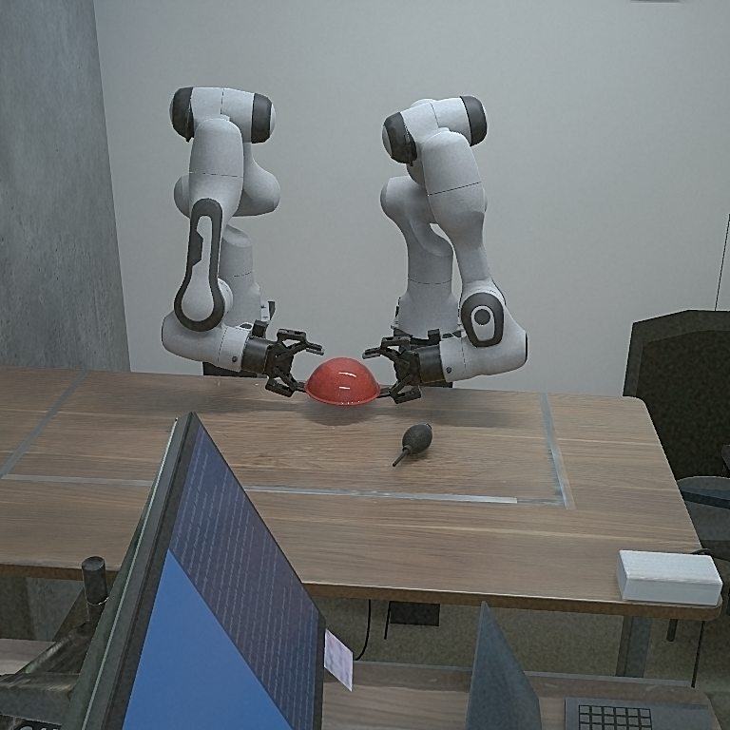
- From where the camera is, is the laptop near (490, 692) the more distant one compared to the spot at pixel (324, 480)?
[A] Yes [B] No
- B
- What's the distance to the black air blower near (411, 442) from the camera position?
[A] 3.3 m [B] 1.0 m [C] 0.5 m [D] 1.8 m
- D
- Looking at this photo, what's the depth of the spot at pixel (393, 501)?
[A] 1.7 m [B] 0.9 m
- A
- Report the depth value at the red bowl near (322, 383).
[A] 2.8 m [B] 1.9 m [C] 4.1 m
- B
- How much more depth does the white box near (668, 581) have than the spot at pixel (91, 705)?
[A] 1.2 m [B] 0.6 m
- B
